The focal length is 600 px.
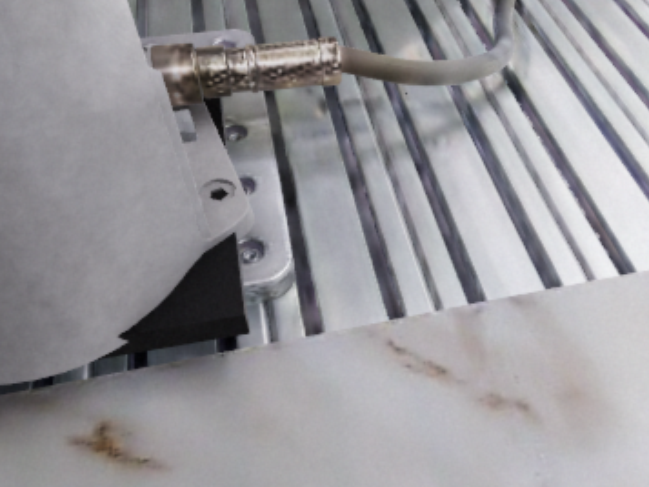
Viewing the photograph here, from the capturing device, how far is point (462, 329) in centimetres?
27.1

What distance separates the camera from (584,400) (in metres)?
0.24

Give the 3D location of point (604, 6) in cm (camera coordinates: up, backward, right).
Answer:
(17.9, -46.2, 21.7)

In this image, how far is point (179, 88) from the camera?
0.31 metres

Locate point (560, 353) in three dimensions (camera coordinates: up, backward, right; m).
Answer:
(-0.051, -0.259, 0.108)

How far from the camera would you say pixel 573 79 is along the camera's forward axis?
40.6 centimetres

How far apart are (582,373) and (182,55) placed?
0.789 ft

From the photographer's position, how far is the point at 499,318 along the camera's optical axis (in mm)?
274

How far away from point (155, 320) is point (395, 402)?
0.10 meters

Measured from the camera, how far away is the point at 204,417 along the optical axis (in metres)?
0.25

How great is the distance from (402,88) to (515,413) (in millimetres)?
237

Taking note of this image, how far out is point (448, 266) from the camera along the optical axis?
298 mm

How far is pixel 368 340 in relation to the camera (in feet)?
0.89

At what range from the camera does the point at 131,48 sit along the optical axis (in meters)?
0.22

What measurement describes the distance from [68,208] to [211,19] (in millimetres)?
297

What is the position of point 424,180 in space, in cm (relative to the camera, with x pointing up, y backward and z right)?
(3.6, -35.9, 6.2)
